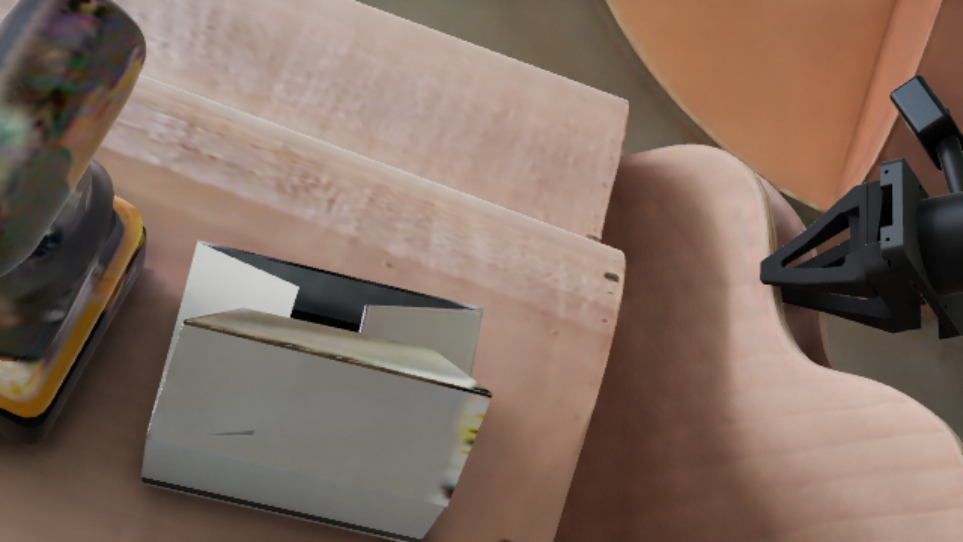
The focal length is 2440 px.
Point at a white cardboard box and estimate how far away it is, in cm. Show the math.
Pixel: (241, 435)
Edges: (165, 361), (475, 435)
Size in the image = sqrt((475 - 165)^2 + (435 - 361)^2) = 319 px
Real size: about 12.9 cm
Depth = focal length * real size / size in the image = 2440 * 12.9 / 319 = 98.7 cm
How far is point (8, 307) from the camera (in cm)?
104.7
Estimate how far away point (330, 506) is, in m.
1.078
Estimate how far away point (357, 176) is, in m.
1.211
